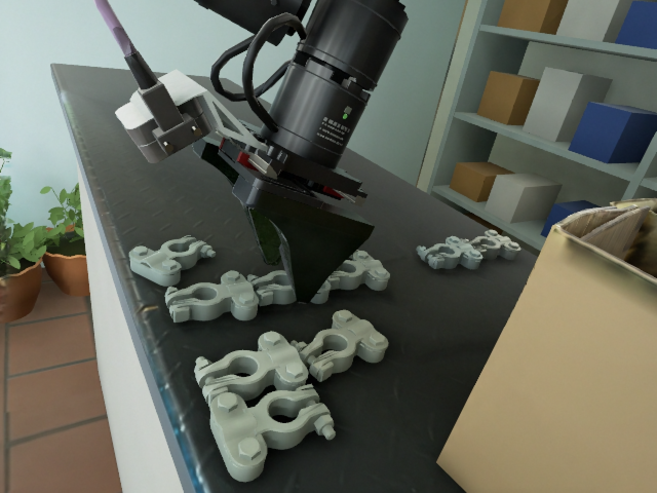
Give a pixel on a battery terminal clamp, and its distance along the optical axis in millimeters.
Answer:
(347, 326), 314 millimeters

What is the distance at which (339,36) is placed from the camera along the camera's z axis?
0.255 m

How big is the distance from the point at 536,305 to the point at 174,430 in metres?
0.196

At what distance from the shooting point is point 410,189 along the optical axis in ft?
2.154

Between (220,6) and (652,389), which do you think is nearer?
(652,389)

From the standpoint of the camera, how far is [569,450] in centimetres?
18.2

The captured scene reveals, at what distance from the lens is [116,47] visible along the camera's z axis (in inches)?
66.87

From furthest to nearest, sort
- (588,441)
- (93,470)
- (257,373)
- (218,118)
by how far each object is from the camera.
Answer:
1. (93,470)
2. (257,373)
3. (218,118)
4. (588,441)

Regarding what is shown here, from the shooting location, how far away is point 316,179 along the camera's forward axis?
0.900ft

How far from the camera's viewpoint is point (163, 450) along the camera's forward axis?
48.1 cm

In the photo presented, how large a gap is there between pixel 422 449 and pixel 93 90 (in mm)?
914

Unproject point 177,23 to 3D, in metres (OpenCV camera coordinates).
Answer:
(-0.613, -0.903, 1.765)

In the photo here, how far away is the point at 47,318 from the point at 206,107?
1796mm

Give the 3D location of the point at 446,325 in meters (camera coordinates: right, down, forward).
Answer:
(0.097, 0.065, 0.362)

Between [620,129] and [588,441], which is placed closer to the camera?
[588,441]

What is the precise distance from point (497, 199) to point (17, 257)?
6.567ft

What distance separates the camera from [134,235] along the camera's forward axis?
15.91 inches

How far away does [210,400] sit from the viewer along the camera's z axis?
0.243m
